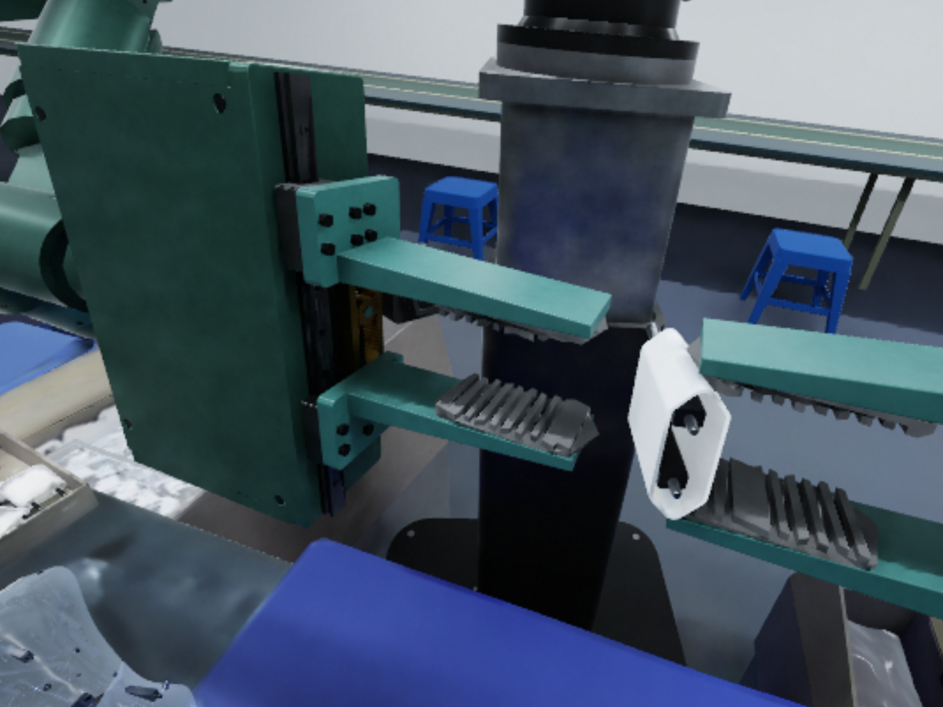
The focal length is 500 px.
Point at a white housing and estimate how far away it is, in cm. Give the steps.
Location: (654, 394)
Edges: (656, 335), (701, 503)
Span in the image = sqrt((701 - 656)**2 + (503 - 335)**2) = 174 px
True span ~ 4.2 cm
Depth = focal length * true span / span in the image = 500 * 4.2 / 174 = 12.1 cm
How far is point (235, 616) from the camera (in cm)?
39.8
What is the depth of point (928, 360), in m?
0.106
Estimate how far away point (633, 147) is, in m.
0.312
